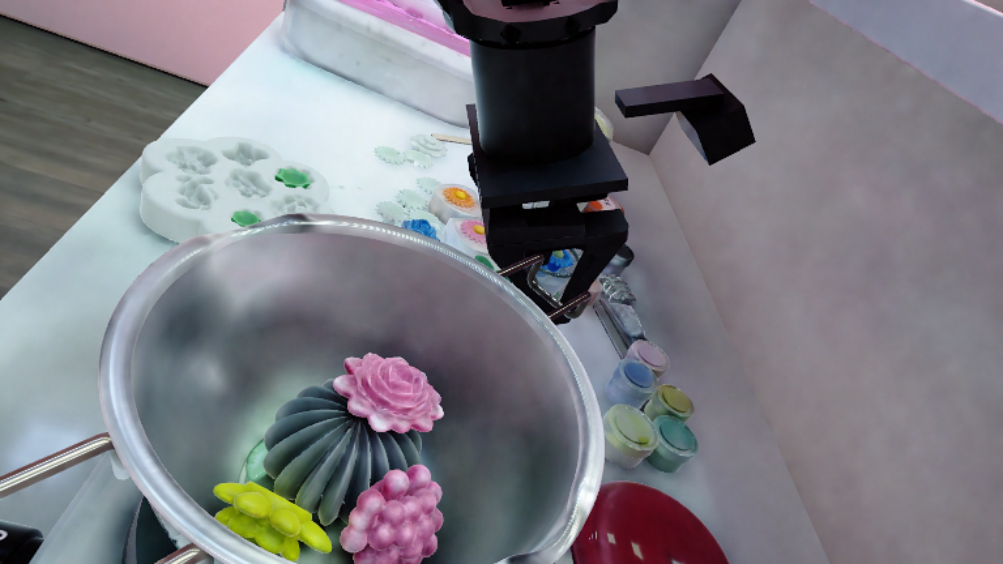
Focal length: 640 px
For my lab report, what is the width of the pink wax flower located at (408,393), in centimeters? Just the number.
4
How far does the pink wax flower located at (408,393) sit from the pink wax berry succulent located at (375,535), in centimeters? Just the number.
4
